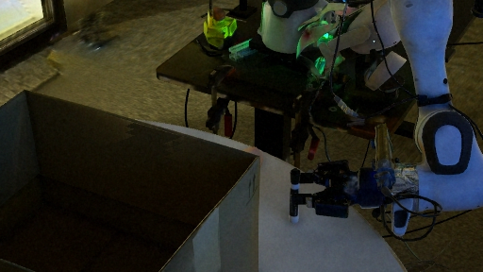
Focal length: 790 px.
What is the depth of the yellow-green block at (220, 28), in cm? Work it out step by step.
Real span: about 10.8 cm
Opposite edges: (220, 7), (220, 50)
Span in pixels = 50 - 7 = 43 px
Depth = focal length * real span / span in pixels = 790 * 10.8 / 43 = 198.4 cm
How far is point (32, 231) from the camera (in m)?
1.454
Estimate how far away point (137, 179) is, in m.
1.359
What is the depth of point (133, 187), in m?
1.372
